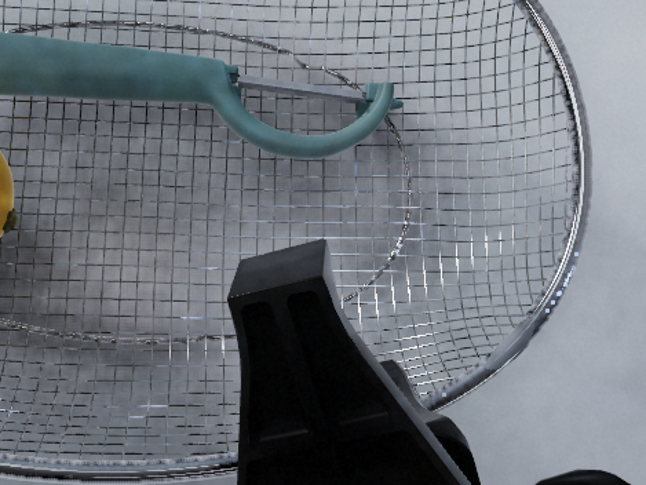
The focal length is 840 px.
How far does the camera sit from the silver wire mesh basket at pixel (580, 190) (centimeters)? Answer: 28.3 centimetres
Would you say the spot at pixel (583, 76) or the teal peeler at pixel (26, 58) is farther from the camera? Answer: the spot at pixel (583, 76)
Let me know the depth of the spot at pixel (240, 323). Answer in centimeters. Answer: 16.7 centimetres
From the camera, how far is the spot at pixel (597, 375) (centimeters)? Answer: 33.8 centimetres
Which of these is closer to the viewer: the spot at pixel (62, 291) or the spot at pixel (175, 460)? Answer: the spot at pixel (175, 460)
